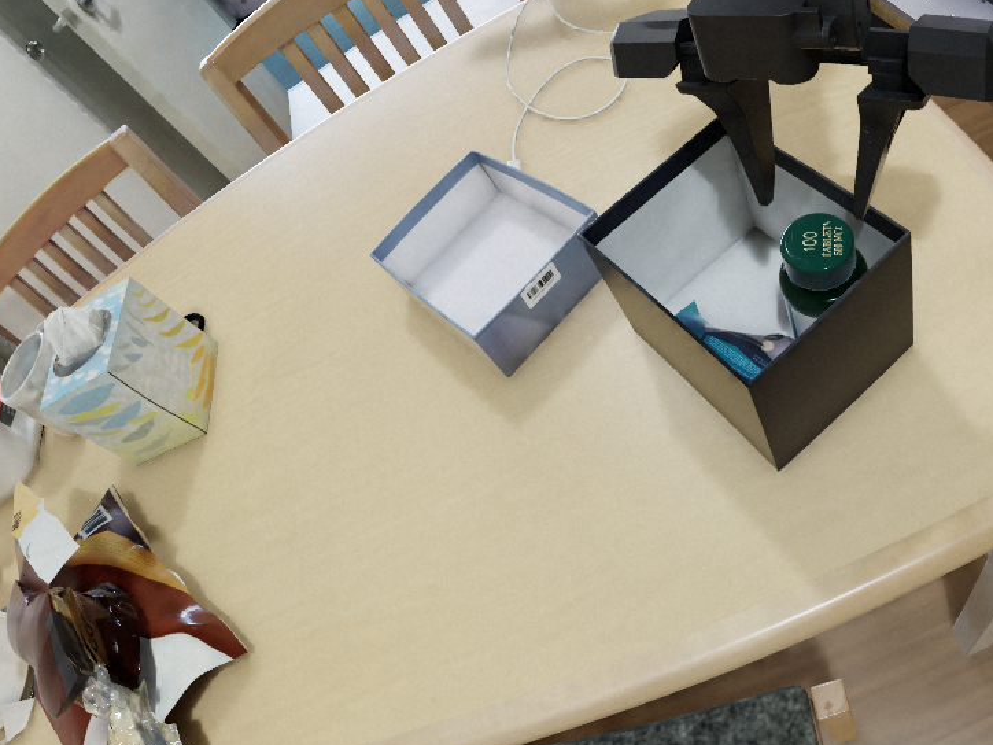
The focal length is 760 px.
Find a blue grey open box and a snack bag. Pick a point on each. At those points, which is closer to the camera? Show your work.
Blue grey open box: at (476, 254), depth ≈ 63.1 cm
Snack bag: at (81, 646), depth ≈ 48.8 cm
Compare the depths: 48.8 < 63.1
Closer to the camera: snack bag
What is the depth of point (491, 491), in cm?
51.8
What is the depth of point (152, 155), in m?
1.048
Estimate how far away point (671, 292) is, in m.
0.513
